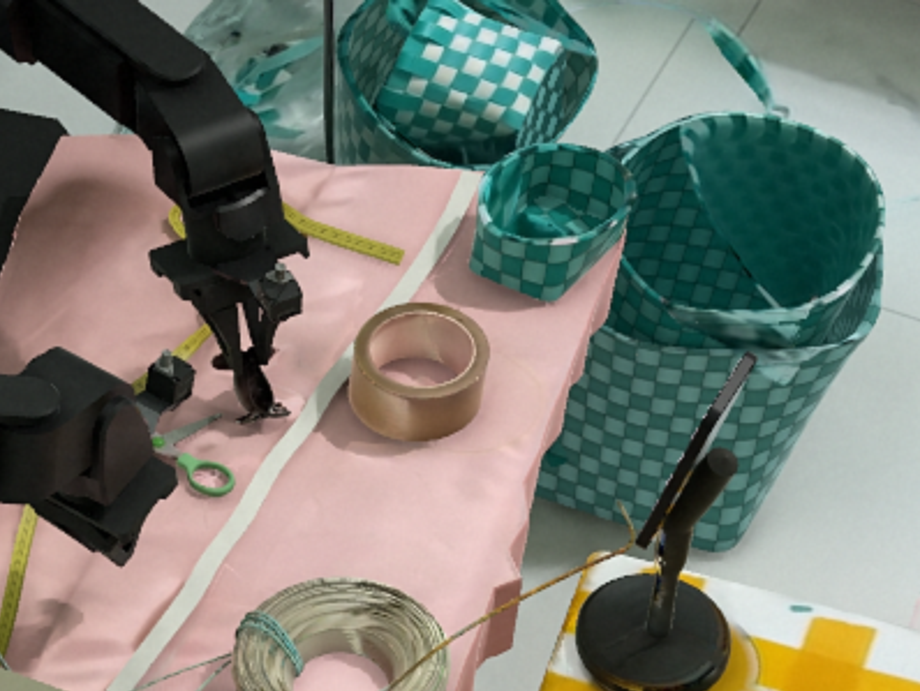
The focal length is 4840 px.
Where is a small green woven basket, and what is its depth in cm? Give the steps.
Position in the image: (544, 197)
Edges: (521, 293), (574, 143)
Span in the image = √((574 - 521)² + (293 - 143)²) = 159 px
Real span ≈ 12.8 cm
Distance from the camera = focal length · real span / span in the image = 4840 · 12.8 / 159 = 389.6 cm
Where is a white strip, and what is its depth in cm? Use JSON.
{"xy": [225, 544], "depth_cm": 348.1}
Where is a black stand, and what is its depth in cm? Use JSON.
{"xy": [655, 620], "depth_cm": 333.5}
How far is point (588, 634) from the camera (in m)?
3.350
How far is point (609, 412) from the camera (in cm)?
382.8
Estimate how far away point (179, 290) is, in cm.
345.5
